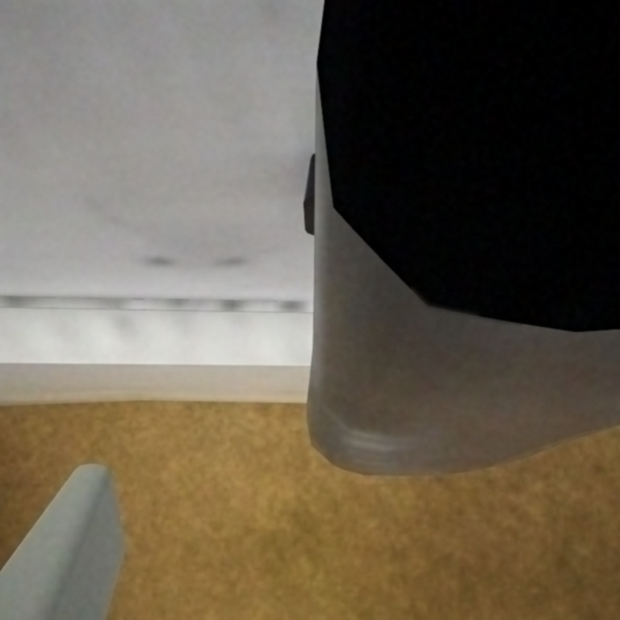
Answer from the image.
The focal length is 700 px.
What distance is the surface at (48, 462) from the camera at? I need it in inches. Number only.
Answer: 18.4
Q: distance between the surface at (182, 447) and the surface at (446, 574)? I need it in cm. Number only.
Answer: 19.2
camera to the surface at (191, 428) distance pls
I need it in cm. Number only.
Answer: 47.3
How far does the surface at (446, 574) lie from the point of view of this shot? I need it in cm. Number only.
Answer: 45.1
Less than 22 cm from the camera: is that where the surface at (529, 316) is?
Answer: yes
